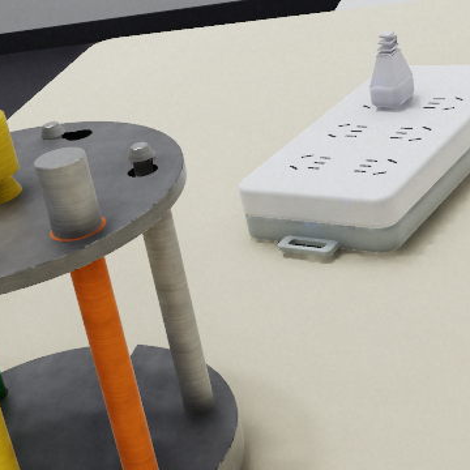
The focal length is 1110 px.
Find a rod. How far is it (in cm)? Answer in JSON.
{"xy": [97, 294], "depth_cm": 34.8}
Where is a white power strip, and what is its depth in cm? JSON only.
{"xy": [379, 191], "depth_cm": 52.7}
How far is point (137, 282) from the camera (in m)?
0.568
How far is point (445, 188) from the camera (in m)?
0.567
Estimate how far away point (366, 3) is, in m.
1.244
